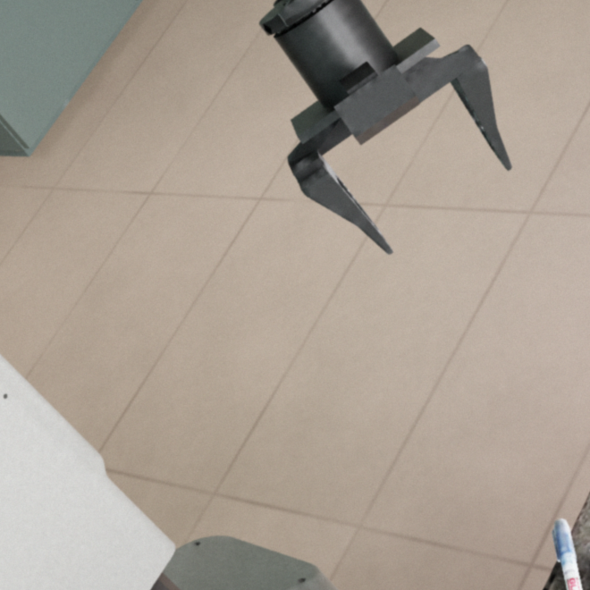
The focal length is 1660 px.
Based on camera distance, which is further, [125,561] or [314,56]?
[125,561]

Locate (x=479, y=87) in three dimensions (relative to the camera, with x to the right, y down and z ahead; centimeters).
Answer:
(11.3, -12.7, 101.6)

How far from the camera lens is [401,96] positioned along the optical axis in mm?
940

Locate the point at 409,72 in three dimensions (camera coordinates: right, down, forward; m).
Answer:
(0.070, -0.135, 1.010)

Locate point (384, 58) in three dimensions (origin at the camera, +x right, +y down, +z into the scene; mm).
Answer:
(55, -144, 1016)

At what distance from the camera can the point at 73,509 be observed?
1.400 m

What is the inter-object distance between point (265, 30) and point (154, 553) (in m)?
0.606

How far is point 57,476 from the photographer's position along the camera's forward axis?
1.384 metres

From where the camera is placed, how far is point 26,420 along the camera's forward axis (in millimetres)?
1354

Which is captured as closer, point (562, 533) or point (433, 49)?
point (433, 49)

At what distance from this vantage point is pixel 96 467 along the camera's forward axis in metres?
1.412

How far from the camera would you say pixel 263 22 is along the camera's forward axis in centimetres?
101.8

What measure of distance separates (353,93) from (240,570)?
3.530 feet

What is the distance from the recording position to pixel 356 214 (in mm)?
1038

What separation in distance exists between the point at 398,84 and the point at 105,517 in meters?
0.616

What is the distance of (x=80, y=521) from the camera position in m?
1.406

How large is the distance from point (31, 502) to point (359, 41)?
0.548 metres

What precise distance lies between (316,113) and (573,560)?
37.7 cm

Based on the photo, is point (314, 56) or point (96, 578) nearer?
point (314, 56)

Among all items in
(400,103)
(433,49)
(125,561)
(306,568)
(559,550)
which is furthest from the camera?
(306,568)

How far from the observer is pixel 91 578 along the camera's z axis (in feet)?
4.669

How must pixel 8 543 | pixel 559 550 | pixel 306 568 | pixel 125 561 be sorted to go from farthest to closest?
pixel 306 568, pixel 125 561, pixel 8 543, pixel 559 550

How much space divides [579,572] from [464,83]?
377 millimetres
